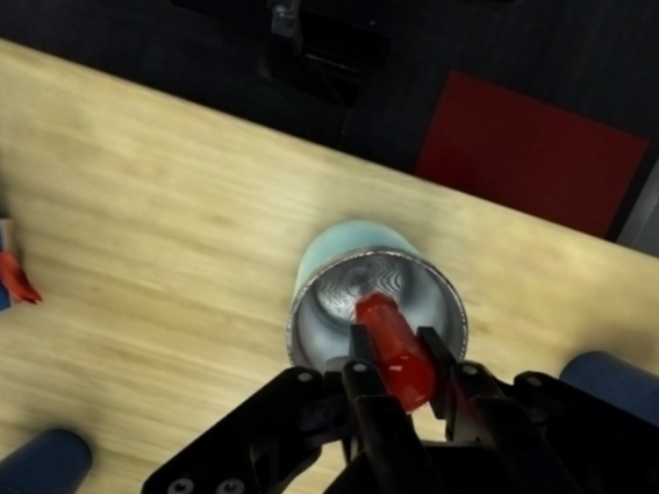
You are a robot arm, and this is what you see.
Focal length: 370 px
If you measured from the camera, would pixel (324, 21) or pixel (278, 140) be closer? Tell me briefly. I'd say pixel (278, 140).
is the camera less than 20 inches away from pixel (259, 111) no
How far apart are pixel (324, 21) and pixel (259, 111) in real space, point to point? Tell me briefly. Best guess: 11.0 inches.
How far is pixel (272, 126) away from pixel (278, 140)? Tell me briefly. Looks like 32.1 inches.
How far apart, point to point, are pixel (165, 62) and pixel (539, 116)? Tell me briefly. Straight line: 40.9 inches.
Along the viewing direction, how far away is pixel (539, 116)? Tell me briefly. Roughly 40.6 inches.
